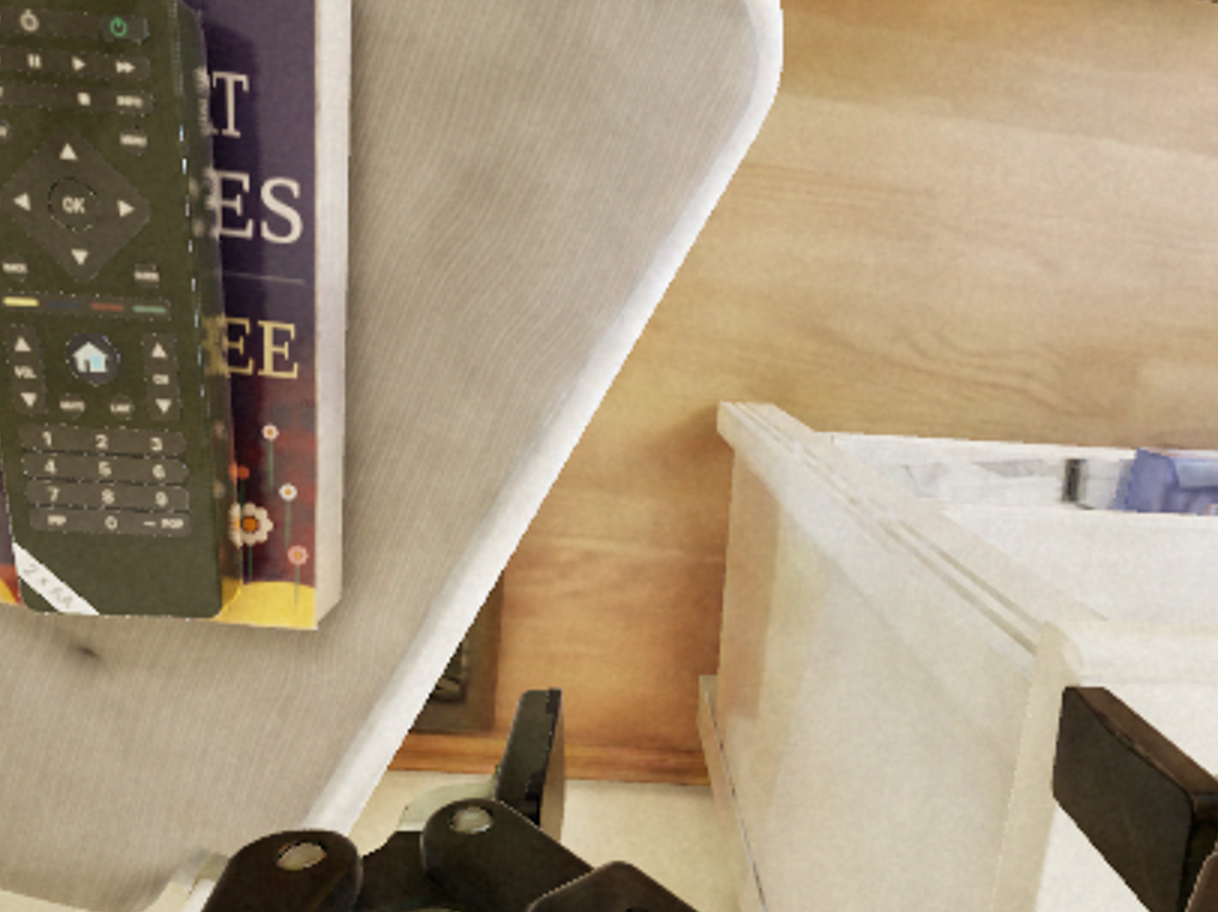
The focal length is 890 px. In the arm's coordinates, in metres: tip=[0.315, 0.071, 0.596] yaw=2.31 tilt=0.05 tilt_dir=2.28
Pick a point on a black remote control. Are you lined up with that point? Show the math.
Black remote control: at (118, 337)
Going straight down, the gripper lands at: (634, 384)
Offset right in the image ~ -0.160 m
Offset up in the image ~ 0.063 m
Image right, in the arm's axes = (cos(yaw), sin(yaw)) = (cos(2.31), sin(2.31)) = (-0.674, 0.739)
Image up, in the arm's axes = (-sin(yaw), cos(yaw)) = (-0.739, -0.674)
Move = offset right * image right + offset up * image up = -0.160 * (-0.674, 0.739) + 0.063 * (-0.739, -0.674) = (0.061, -0.161) m
New position = tip + move = (0.315, 0.071) + (0.061, -0.161) = (0.376, -0.090) m
Distance to move = sqrt(0.061**2 + (-0.161)**2) = 0.172 m
Lined up (within 0.02 m)? 0.172 >= 0.02, so no
